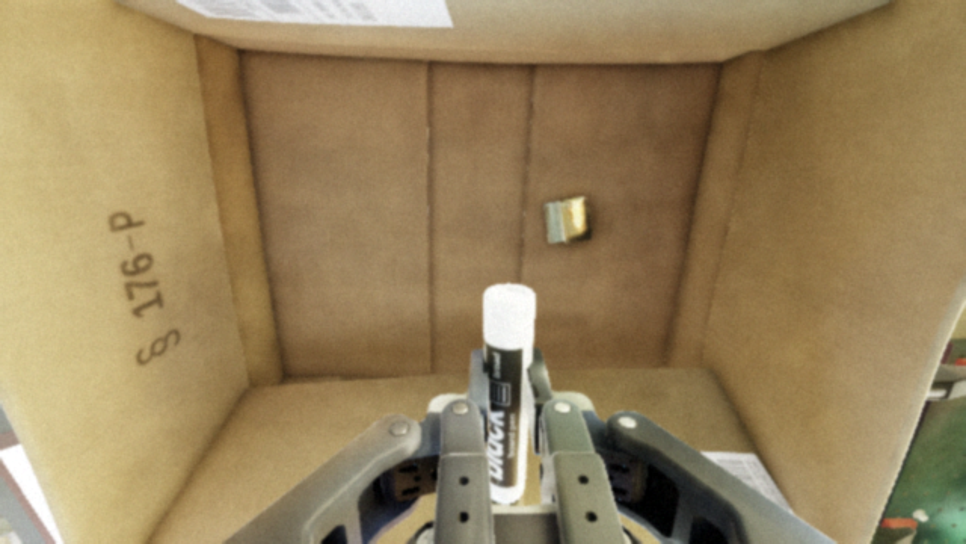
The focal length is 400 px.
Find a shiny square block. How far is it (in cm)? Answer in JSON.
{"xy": [572, 228], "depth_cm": 41.0}
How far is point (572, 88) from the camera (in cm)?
38.3
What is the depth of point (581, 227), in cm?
40.7
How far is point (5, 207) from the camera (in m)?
0.19
